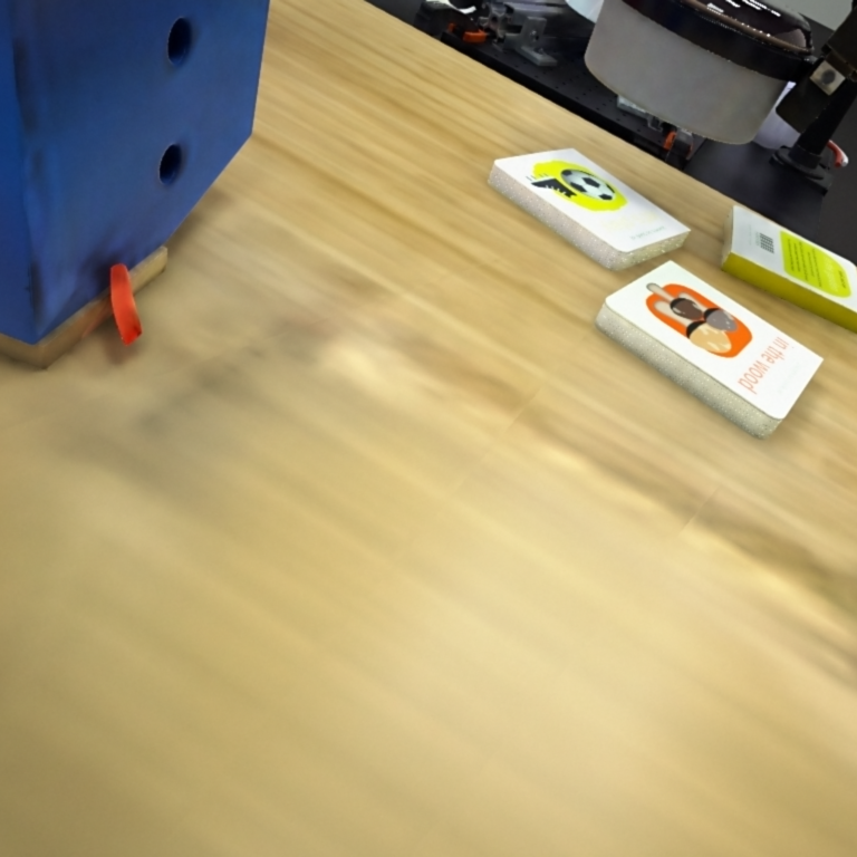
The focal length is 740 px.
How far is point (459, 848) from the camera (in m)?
0.167
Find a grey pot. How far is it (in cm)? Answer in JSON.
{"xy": [714, 87], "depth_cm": 41.3}
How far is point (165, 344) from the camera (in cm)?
24.8
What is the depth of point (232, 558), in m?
0.199
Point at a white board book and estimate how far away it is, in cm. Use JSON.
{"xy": [799, 265], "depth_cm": 49.2}
